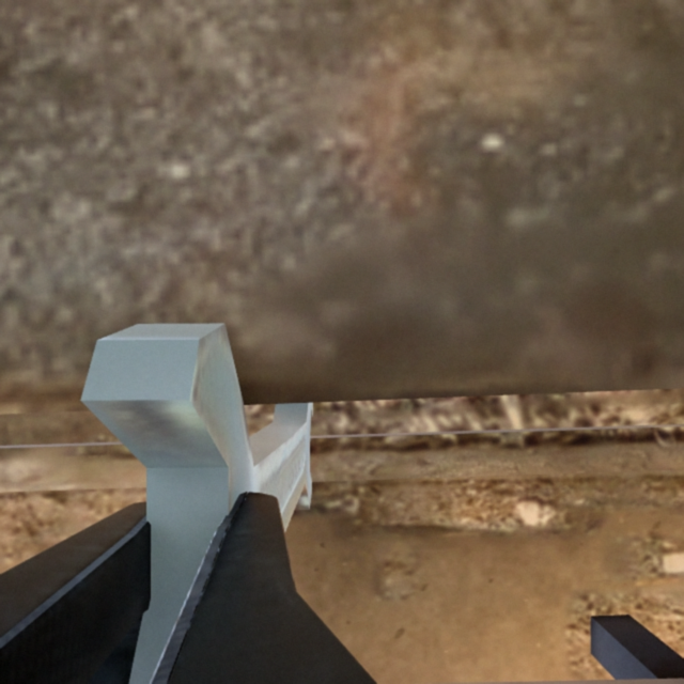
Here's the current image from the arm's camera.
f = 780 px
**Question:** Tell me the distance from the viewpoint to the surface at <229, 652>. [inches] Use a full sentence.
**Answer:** Along the camera's viewing axis, the surface at <229, 652> is 2.0 in out.

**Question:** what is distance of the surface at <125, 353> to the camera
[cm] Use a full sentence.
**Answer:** The surface at <125, 353> lies at roughly 6.9 cm from the camera.

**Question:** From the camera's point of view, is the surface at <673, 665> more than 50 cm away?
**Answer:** yep

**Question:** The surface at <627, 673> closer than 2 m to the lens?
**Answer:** yep

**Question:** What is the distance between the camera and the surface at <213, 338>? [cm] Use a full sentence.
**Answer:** The surface at <213, 338> sits 7.7 cm from the camera.

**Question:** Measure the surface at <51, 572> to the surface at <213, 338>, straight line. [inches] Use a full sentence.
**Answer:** The vector from the surface at <51, 572> to the surface at <213, 338> has a length of 1.0 in.

